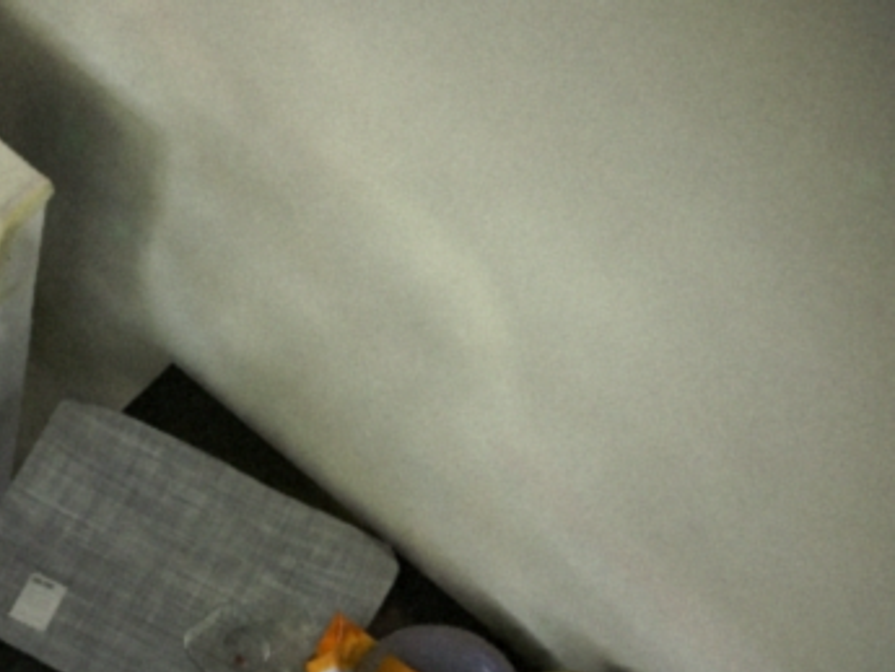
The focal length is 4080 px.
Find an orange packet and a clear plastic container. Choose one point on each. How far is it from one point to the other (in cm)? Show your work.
Orange packet: pixel (338, 662), depth ≈ 464.1 cm
Clear plastic container: pixel (219, 629), depth ≈ 470.9 cm
Difference across the image ≈ 14.0 cm
Depth difference = 470.9 - 464.1 = 6.8 cm
Total distance = sqrt(difference across the image^2 + depth difference^2) = sqrt(14.0^2 + 6.8^2) = 15.6 cm
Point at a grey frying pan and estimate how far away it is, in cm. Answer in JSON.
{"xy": [424, 652], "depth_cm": 471.0}
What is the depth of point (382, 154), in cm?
419.2
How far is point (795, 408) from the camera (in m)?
3.949
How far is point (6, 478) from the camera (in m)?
5.070
